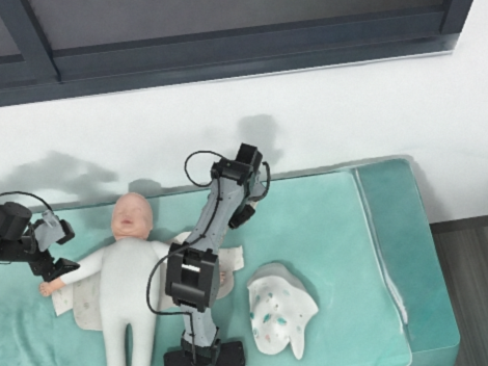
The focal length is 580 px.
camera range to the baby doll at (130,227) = 5 ft
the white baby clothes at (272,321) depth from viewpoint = 5 ft
